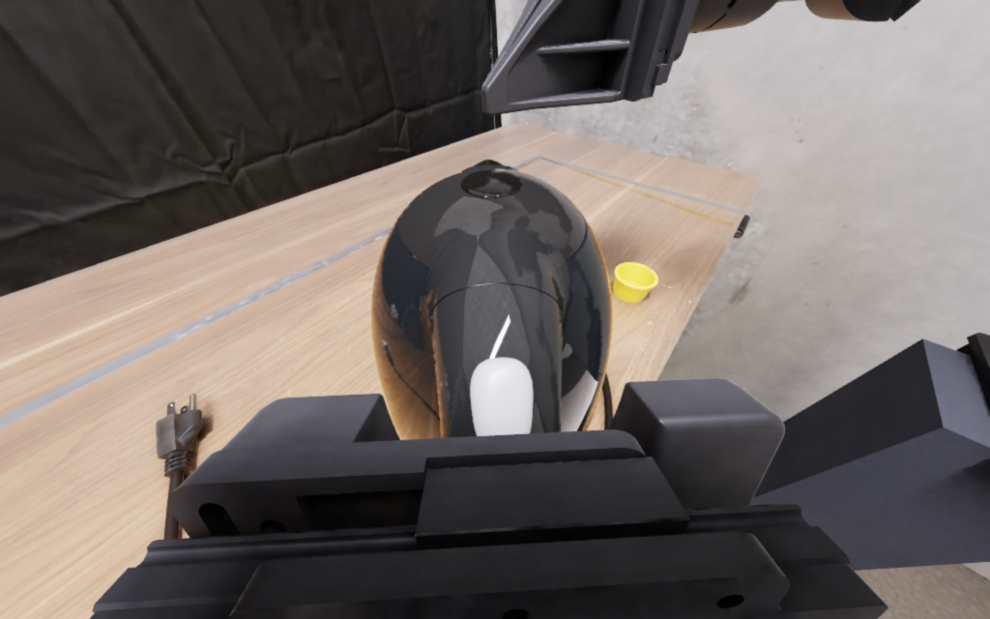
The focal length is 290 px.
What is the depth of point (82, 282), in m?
0.425
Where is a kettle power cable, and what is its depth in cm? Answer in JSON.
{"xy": [179, 443], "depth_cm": 25.0}
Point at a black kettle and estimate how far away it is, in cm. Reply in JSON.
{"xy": [450, 340], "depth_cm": 8.6}
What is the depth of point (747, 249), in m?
0.785
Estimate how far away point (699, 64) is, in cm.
65.7
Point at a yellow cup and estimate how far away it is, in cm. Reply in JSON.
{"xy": [628, 290], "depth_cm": 38.0}
